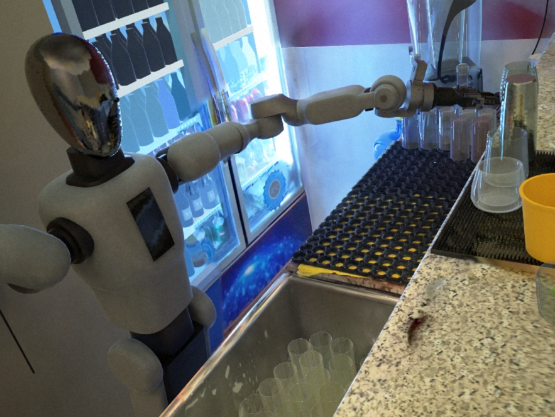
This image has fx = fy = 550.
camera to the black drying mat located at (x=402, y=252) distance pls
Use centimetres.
146 cm
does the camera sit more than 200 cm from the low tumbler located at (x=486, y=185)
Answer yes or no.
no
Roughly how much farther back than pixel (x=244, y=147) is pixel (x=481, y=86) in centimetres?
57 cm
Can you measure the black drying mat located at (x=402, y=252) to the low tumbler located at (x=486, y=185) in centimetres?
45 cm
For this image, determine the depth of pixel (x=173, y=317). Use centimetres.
128 cm
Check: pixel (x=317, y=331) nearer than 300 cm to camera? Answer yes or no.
yes
